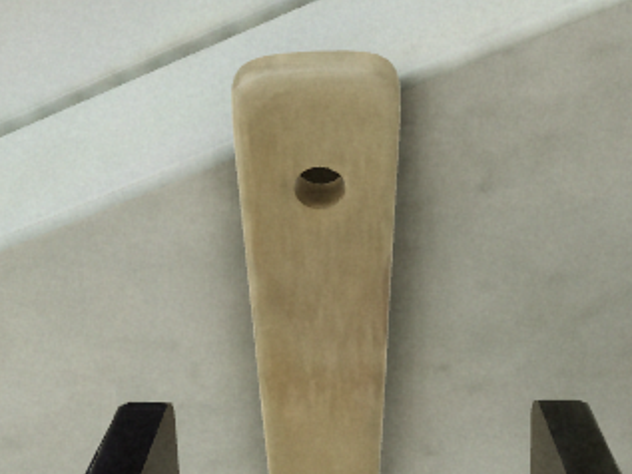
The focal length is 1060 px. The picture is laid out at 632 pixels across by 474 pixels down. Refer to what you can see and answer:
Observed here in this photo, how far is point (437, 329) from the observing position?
19.7 centimetres

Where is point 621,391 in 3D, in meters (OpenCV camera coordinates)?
(0.061, 0.031, 0.207)

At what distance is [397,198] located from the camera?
177 millimetres

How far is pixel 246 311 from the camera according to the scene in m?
0.194

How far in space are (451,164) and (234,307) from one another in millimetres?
50

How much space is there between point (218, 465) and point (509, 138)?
0.326ft

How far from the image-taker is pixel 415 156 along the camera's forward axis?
6.73 inches

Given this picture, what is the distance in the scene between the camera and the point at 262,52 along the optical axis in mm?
188

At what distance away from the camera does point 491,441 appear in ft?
0.714

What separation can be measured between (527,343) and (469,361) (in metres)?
0.012

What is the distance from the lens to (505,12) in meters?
0.160

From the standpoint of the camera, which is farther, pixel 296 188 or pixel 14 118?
pixel 14 118

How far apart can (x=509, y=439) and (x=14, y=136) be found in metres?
0.117

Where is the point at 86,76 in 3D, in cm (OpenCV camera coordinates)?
(-5.5, -3.9, 25.8)

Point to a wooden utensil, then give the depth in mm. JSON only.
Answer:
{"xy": [302, 365], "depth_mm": 192}

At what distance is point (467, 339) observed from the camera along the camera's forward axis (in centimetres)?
19.8

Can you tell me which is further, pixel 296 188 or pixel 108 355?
pixel 108 355

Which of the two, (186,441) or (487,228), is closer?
(487,228)
